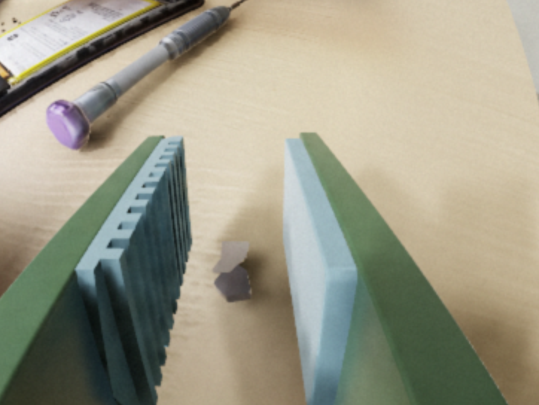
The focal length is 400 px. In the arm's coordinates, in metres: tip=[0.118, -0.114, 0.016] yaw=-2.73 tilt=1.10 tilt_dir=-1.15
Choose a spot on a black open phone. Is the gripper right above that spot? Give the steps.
Black open phone: pixel (43, 40)
Where the gripper would land: (238, 248)
Offset right in the picture ≈ -0.095 m
Offset up in the picture ≈ 0.112 m
Picture right, in the arm's axes = (cos(yaw), sin(yaw)) = (cos(-2.73), sin(-2.73)) = (-0.916, -0.400)
Picture up, in the arm's axes = (-sin(yaw), cos(yaw)) = (0.400, -0.916)
Move = offset right · picture right + offset up · picture up = -0.095 · (-0.916, -0.400) + 0.112 · (0.400, -0.916) = (0.132, -0.065) m
New position = tip + move = (0.118, -0.114) + (0.132, -0.065) = (0.250, -0.179) m
Length of the move = √(0.132² + (-0.065)²) = 0.147 m
Lined up (within 0.02 m)? 0.147 ≥ 0.02, so no
